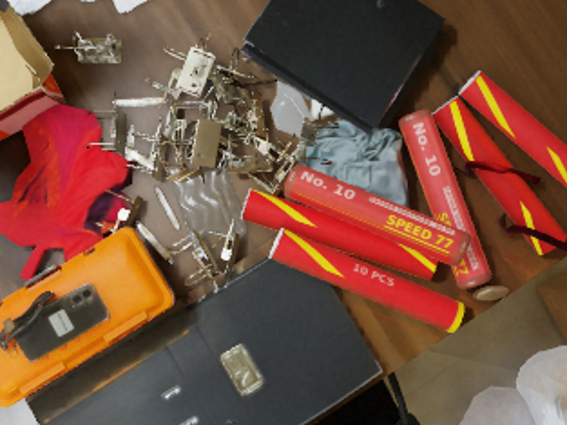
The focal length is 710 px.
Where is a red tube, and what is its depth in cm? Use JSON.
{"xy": [457, 114], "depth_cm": 152.9}
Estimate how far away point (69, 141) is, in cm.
150.4
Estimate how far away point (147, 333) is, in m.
1.475
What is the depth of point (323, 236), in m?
1.488
